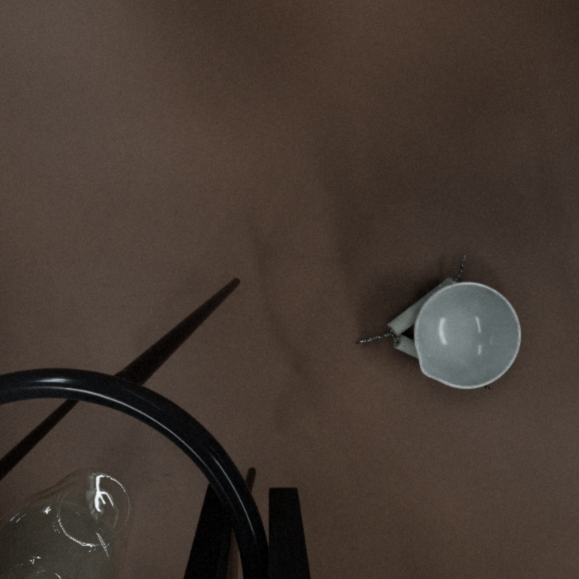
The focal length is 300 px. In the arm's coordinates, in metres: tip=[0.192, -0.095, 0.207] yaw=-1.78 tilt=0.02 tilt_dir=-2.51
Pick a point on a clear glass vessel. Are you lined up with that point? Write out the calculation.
Clear glass vessel: at (80, 569)
Spot straight below the gripper: (257, 361)
Error right in the picture ~ -0.093 m
Error up in the picture ~ -0.093 m
Picture right, in the arm's axes = (cos(yaw), sin(yaw)) = (cos(-1.78), sin(-1.78)) = (-0.208, -0.978)
Picture up, in the arm's axes = (-sin(yaw), cos(yaw)) = (0.978, -0.208)
Move = error right * picture right + error up * picture up = -0.093 * (-0.208, -0.978) + (-0.093) * (0.978, -0.208) = (-0.072, 0.110) m
New position = tip + move = (0.192, -0.095) + (-0.072, 0.110) = (0.120, 0.015) m
Distance to move = sqrt((-0.072)**2 + 0.110**2) = 0.131 m
Lined up (within 0.02 m)? 0.131 >= 0.02, so no
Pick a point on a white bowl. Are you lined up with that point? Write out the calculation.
White bowl: at (474, 354)
Spot straight below the gripper: (257, 361)
Error right in the picture ~ 0.146 m
Error up in the picture ~ 0.007 m
Picture right, in the arm's axes = (cos(yaw), sin(yaw)) = (cos(-1.78), sin(-1.78)) = (-0.208, -0.978)
Picture up, in the arm's axes = (-sin(yaw), cos(yaw)) = (0.978, -0.208)
Move = error right * picture right + error up * picture up = 0.146 * (-0.208, -0.978) + 0.007 * (0.978, -0.208) = (-0.024, -0.144) m
New position = tip + move = (0.192, -0.095) + (-0.024, -0.144) = (0.168, -0.239) m
Distance to move = sqrt((-0.024)**2 + (-0.144)**2) = 0.146 m
Lined up (within 0.02 m)? 0.146 >= 0.02, so no
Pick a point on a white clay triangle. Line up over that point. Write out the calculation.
White clay triangle: at (402, 344)
Spot straight below the gripper: (257, 361)
Error right in the picture ~ 0.099 m
Error up in the picture ~ 0.014 m
Picture right, in the arm's axes = (cos(yaw), sin(yaw)) = (cos(-1.78), sin(-1.78)) = (-0.208, -0.978)
Picture up, in the arm's axes = (-sin(yaw), cos(yaw)) = (0.978, -0.208)
Move = error right * picture right + error up * picture up = 0.099 * (-0.208, -0.978) + 0.014 * (0.978, -0.208) = (-0.007, -0.100) m
New position = tip + move = (0.192, -0.095) + (-0.007, -0.100) = (0.185, -0.195) m
Distance to move = sqrt((-0.007)**2 + (-0.100)**2) = 0.100 m
Lined up already (within 0.02 m)? 0.100 >= 0.02, so no
